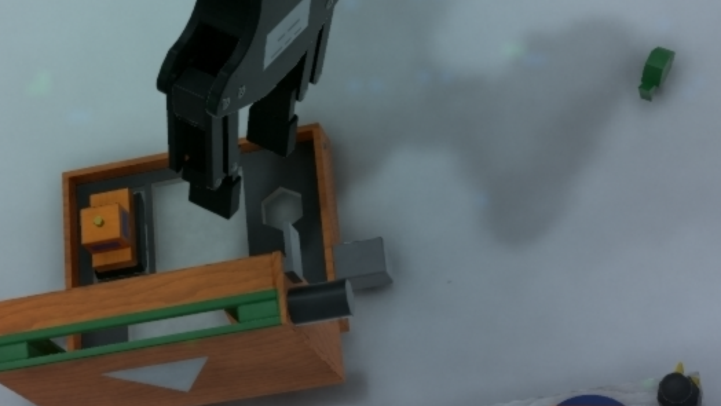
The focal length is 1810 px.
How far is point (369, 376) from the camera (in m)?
0.742
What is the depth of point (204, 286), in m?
0.661
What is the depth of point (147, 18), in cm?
84.7
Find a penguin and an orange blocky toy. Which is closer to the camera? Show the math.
Penguin: at (672, 390), depth ≈ 63.3 cm
Orange blocky toy: at (120, 222), depth ≈ 77.1 cm
Comparison: 63.3 < 77.1
Closer to the camera: penguin
